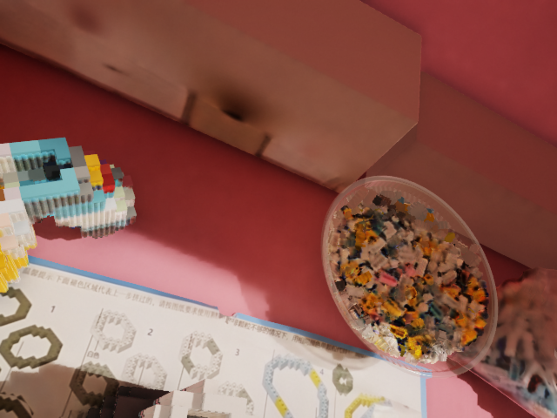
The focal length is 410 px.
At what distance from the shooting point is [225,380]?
27.4 centimetres

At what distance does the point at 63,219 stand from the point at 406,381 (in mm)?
275

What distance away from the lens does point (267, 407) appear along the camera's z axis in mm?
277

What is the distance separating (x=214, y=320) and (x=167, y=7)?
212mm

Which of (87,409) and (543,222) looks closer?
(87,409)

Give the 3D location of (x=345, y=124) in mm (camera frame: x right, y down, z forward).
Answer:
(52, -65, 317)

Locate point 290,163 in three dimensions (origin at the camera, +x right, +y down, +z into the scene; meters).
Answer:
(0.011, -0.041, 0.367)

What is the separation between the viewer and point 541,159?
407mm

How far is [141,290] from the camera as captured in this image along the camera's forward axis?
27.8 centimetres

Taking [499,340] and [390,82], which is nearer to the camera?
[390,82]

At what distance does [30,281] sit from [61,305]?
0.95 inches

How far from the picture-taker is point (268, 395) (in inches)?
11.04

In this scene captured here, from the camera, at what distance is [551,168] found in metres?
0.406

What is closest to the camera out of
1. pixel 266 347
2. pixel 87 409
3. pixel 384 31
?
pixel 87 409

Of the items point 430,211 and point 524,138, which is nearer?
point 430,211

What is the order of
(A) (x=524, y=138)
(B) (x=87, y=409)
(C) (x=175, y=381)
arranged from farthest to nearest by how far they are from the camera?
(A) (x=524, y=138)
(C) (x=175, y=381)
(B) (x=87, y=409)

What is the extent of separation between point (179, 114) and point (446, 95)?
9.84 inches

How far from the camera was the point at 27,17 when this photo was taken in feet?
0.972

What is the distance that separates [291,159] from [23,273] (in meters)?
0.218

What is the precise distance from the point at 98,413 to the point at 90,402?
0.037 ft

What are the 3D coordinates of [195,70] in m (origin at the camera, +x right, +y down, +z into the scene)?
(-0.061, -0.103, 0.304)

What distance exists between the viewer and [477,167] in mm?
358

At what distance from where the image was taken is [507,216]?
39.0 cm
